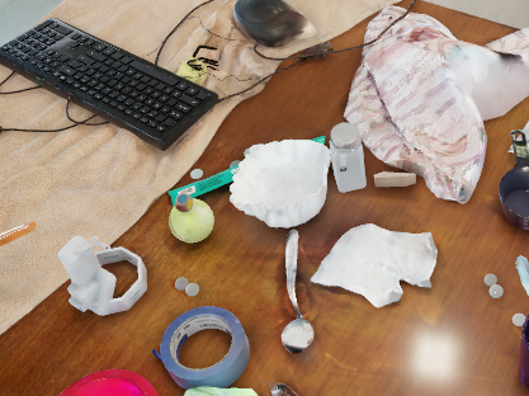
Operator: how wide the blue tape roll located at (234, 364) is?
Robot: Roughly 4.3 inches.
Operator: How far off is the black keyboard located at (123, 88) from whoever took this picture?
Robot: 51.4 inches.
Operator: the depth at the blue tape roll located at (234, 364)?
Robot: Looks like 38.2 inches.
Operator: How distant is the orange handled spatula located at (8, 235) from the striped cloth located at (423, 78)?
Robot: ~25.1 inches
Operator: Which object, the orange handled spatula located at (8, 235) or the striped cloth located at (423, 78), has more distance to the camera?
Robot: The striped cloth lies farther out.
